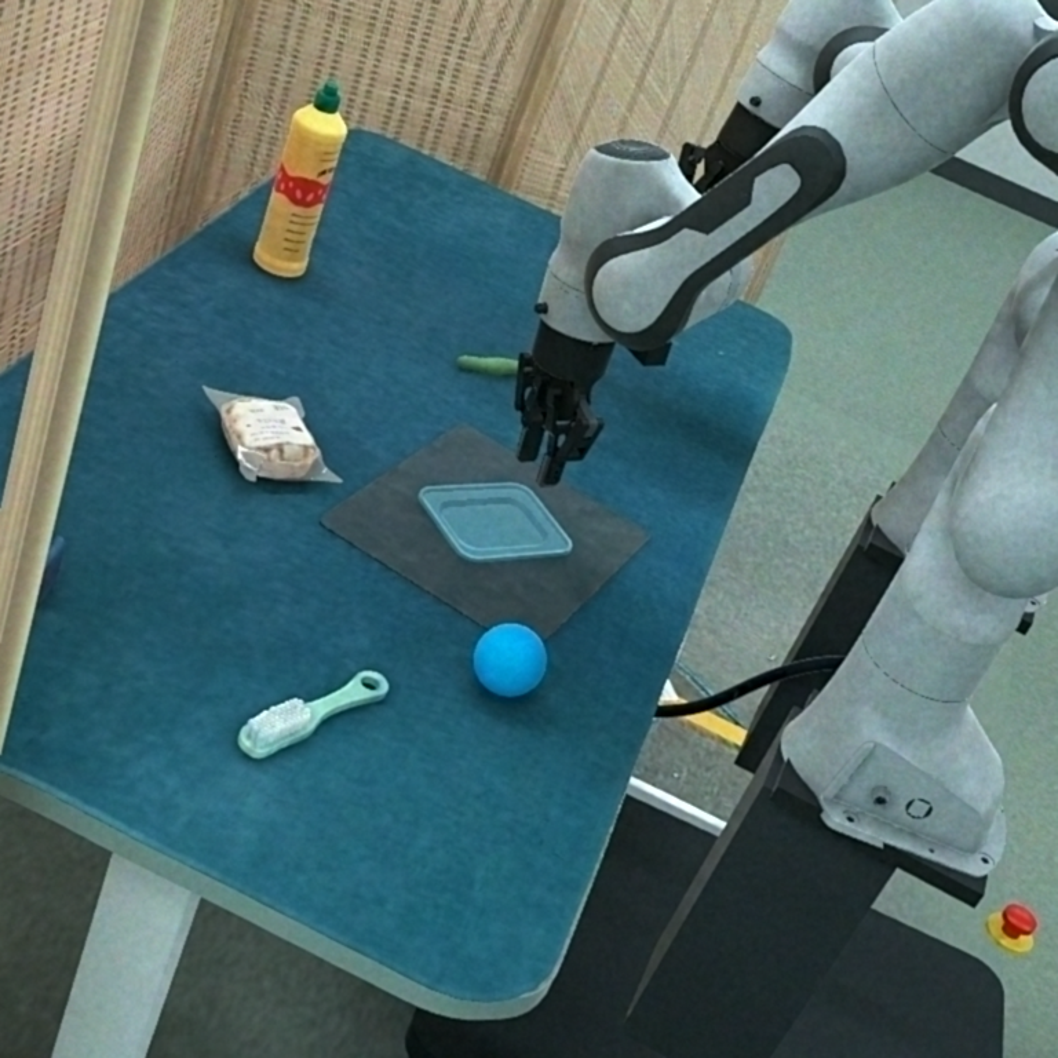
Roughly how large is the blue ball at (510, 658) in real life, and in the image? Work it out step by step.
Actual size ~ 6.4 cm
Opposite edges: (484, 685), (535, 634)
Apparent size = sqrt((535 - 484)**2 + (685 - 634)**2) = 72 px
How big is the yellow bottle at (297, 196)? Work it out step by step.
Actual size ~ 20.1 cm
Opposite edges: (274, 274), (323, 113)
Apparent size = sqrt((323 - 274)**2 + (274 - 113)**2) = 168 px
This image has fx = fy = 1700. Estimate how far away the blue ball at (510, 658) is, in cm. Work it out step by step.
Depth = focal length * actual size / apparent size = 1700 * 6.4 / 72 = 151.1 cm
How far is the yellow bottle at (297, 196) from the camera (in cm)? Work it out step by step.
Depth = focal length * actual size / apparent size = 1700 * 20.1 / 168 = 203.4 cm
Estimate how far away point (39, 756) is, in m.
1.266
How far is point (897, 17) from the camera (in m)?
1.771
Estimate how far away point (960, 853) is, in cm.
152.3
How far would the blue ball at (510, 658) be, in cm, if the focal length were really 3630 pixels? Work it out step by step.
Depth = focal length * actual size / apparent size = 3630 * 6.4 / 72 = 322.7 cm
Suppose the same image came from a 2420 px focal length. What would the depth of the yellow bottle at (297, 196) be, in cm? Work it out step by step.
Depth = focal length * actual size / apparent size = 2420 * 20.1 / 168 = 289.5 cm
